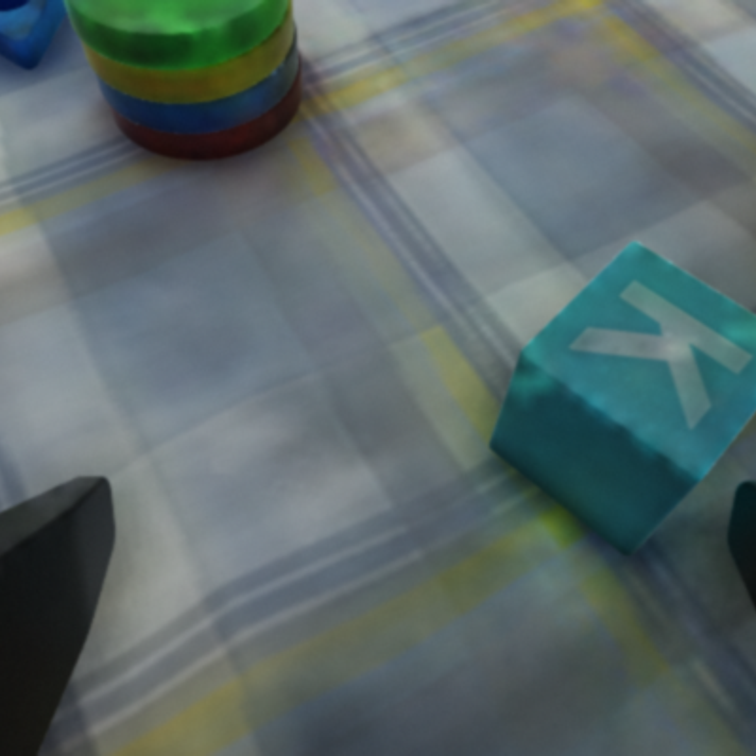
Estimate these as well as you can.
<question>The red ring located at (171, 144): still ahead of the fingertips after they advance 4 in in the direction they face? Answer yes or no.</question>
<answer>no</answer>
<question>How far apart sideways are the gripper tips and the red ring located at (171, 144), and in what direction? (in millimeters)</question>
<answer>left by 48 mm</answer>
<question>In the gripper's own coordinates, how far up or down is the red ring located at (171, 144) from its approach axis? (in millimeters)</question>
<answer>up by 45 mm</answer>
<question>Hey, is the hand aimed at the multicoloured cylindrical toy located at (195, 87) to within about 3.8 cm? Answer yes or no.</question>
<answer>no</answer>
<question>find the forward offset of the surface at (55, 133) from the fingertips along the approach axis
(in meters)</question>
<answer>0.086 m</answer>
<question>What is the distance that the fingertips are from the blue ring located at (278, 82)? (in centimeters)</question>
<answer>10.1 cm</answer>
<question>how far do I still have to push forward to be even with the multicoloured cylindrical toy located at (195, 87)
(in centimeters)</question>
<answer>6.6 cm</answer>
